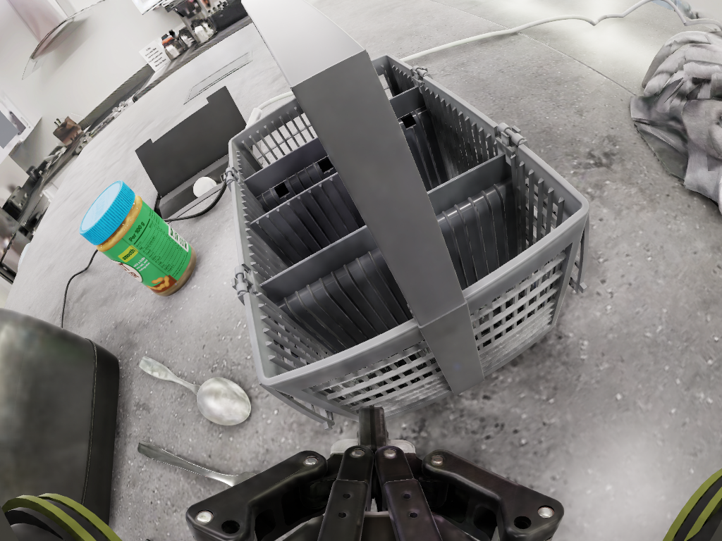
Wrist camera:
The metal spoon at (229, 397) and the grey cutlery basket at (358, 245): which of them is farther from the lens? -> metal spoon
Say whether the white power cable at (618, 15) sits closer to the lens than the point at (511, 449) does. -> no
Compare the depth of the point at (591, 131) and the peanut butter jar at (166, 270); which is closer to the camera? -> point at (591, 131)
